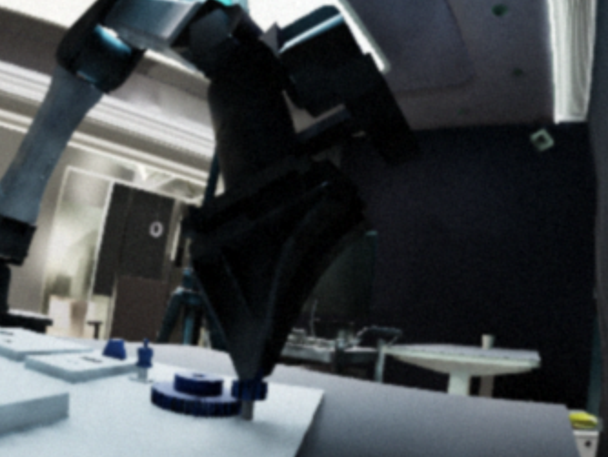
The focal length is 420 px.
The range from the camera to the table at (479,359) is 1308 millimeters.
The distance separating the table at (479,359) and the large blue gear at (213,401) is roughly 1314 millimeters.
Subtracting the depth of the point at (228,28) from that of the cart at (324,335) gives 1192 millimeters.
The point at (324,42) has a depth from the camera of 250 millimeters.
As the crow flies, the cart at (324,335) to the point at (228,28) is 1317 millimeters.
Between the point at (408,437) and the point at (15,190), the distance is 509 millimeters.
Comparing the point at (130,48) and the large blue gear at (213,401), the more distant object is the point at (130,48).
